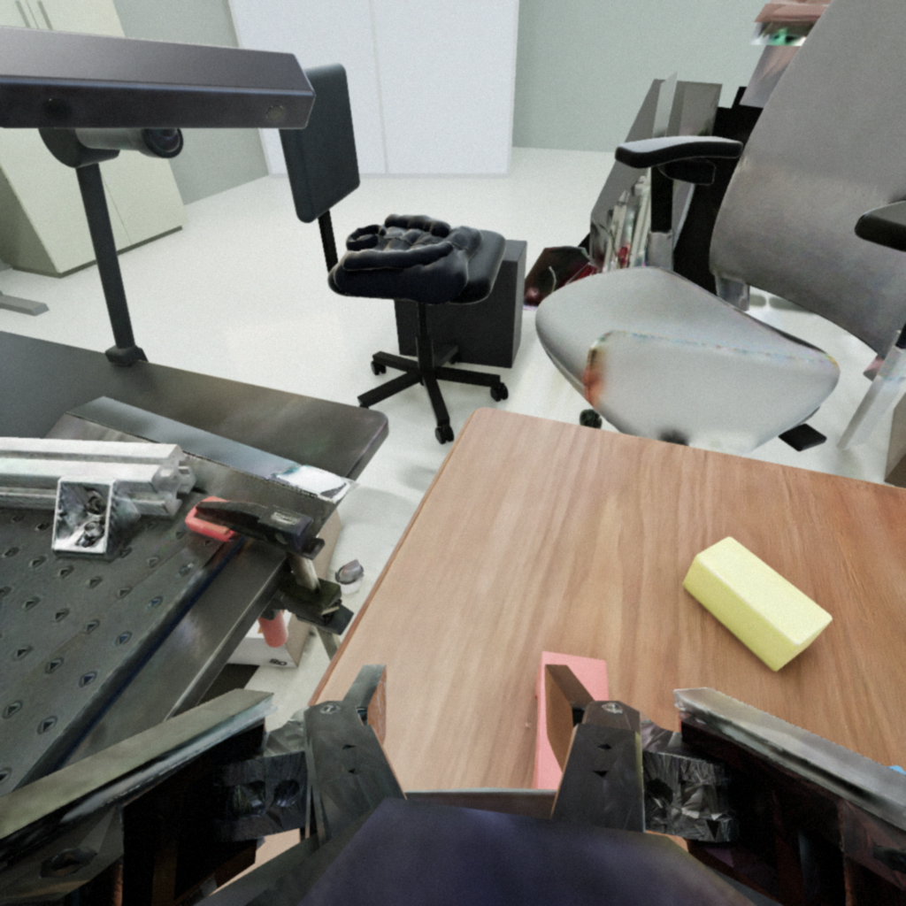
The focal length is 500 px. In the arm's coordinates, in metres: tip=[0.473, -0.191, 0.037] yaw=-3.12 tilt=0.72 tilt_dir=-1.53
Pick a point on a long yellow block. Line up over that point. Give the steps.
Long yellow block: pixel (776, 605)
Spot straight below the gripper: (465, 787)
Gap right in the image ≈ 0.158 m
Gap up in the image ≈ 0.069 m
Image right, in the arm's axes = (cos(yaw), sin(yaw)) = (cos(-3.12), sin(-3.12)) = (-1.000, -0.022)
Image up, in the arm's axes = (-sin(yaw), cos(yaw)) = (0.022, -1.000)
Move = gap right * image right + gap up * image up = 0.158 * (-1.000, -0.022) + 0.069 * (0.022, -1.000) = (-0.156, -0.072) m
Goal = tip + move = (0.473, -0.191) + (-0.156, -0.072) = (0.317, -0.263) m
Length of the move = sqrt((-0.156)^2 + (-0.072)^2) = 0.172 m
Lined up to begin with (within 0.02 m)? 0.172 >= 0.02, so no
